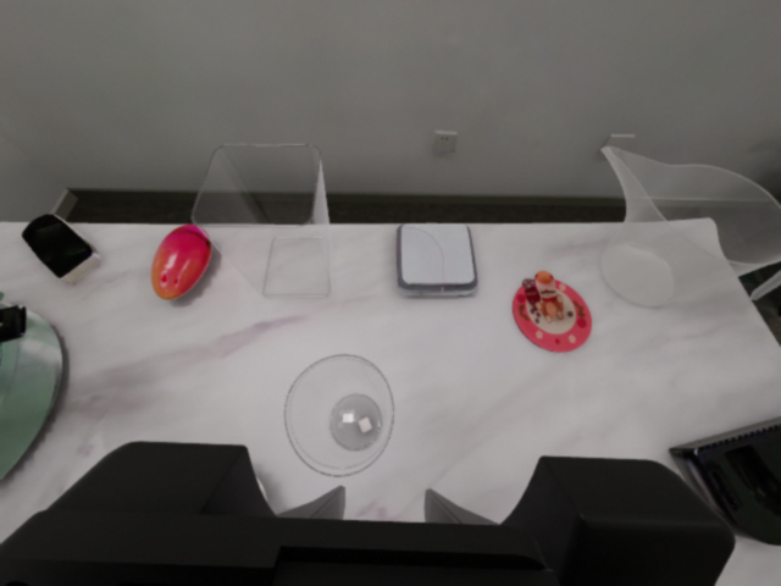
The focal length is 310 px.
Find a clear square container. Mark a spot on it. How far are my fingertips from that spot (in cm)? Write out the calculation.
Where the fingertips would meet: at (385, 495), depth ~ 14.0 cm
Clear square container: at (250, 187), depth ~ 40.1 cm
Ahead = object depth - fingertip depth = 40.1 - 14.0 = 26.1 cm
Right of the fingertips ~ -17.9 cm
Down from the fingertips ~ -22.9 cm
Distance = sqrt(ahead**2 + right**2 + down**2) = sqrt(26.1**2 + (-17.9)**2 + (-22.9)**2) = 39.1 cm
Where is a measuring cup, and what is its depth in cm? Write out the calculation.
Pixel: (704, 219)
Edge pixels: (690, 165), (690, 295)
Size in the image = 295 - 165 = 130 px
Physical size ~ 16.6 cm
Depth = focal length * physical size / size in the image = 310 * 16.6 / 130 = 39.6 cm
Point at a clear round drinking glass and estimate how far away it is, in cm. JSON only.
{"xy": [332, 413], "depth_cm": 37.5}
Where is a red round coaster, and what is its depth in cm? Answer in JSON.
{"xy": [542, 307], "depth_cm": 44.5}
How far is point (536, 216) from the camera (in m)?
1.45
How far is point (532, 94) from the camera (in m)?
1.02
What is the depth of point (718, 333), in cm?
43.5
